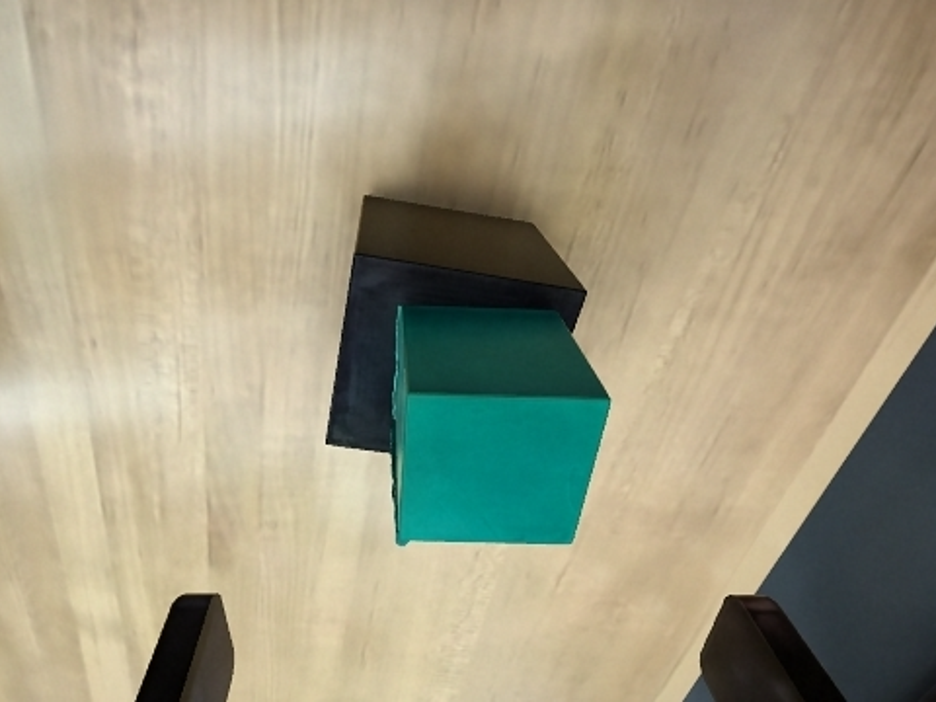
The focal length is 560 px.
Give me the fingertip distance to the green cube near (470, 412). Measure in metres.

The Euclidean distance from the gripper fingertips to the green cube near (470, 412) is 0.030 metres.

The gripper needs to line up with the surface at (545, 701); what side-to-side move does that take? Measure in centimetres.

The horizontal offset in the image from the tool tip to the surface at (545, 701) is 8.9 centimetres to the right.

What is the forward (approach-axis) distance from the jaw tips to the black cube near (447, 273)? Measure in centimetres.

To be level with the black cube near (447, 273), the gripper must still advance 6.8 centimetres.

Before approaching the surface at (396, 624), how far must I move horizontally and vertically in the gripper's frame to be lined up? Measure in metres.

To line the gripper up with the surface at (396, 624) in its own frame, it should move 0.009 metres to the left and 0.213 metres down.

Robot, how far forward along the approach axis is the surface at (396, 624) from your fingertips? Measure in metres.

The surface at (396, 624) lies ahead of the gripper tips, along the gripper axis, by 0.135 metres.

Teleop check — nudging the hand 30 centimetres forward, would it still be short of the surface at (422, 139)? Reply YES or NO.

NO

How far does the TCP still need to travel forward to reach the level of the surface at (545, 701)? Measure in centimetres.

In the pointing direction, the distance still to close between the jaws and the surface at (545, 701) is 13.4 centimetres.

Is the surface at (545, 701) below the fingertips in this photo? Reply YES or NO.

YES.

